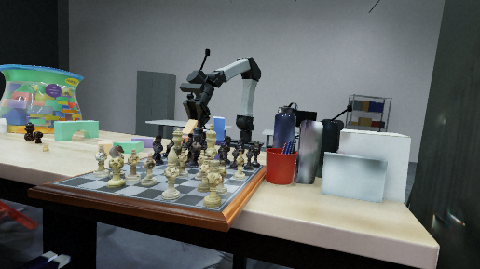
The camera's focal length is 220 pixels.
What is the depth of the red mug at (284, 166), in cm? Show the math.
Real span ≈ 7.8 cm
Edge pixels: (265, 166), (295, 166)
Span in pixels = 295 - 265 = 30 px
Distance from the camera = focal length · real span / span in pixels = 220 · 7.8 / 30 = 57.2 cm
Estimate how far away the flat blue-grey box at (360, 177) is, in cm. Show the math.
Real span ≈ 13.9 cm
Edge pixels: (322, 173), (384, 181)
Span in pixels = √((384 - 322)² + (181 - 173)²) = 63 px
Distance from the camera = focal length · real span / span in pixels = 220 · 13.9 / 63 = 48.5 cm
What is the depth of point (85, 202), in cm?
38.4
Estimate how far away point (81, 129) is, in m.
0.953
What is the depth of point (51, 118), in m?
1.022
